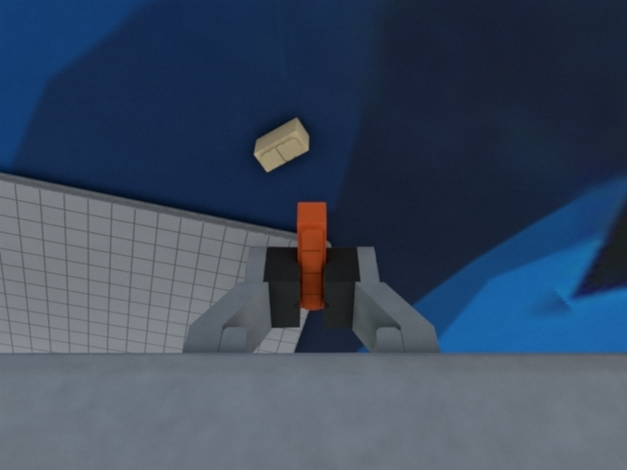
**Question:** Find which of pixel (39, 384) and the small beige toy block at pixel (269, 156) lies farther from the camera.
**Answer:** the small beige toy block at pixel (269, 156)

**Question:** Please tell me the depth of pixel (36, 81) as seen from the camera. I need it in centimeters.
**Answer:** approx. 15.9 centimetres

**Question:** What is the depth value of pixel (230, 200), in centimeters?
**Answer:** approx. 18.6 centimetres

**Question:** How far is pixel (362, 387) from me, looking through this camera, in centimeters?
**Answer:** approx. 9.8 centimetres

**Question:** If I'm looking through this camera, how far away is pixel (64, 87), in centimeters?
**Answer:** approx. 16.1 centimetres

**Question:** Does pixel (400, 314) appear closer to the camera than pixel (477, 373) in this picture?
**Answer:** no

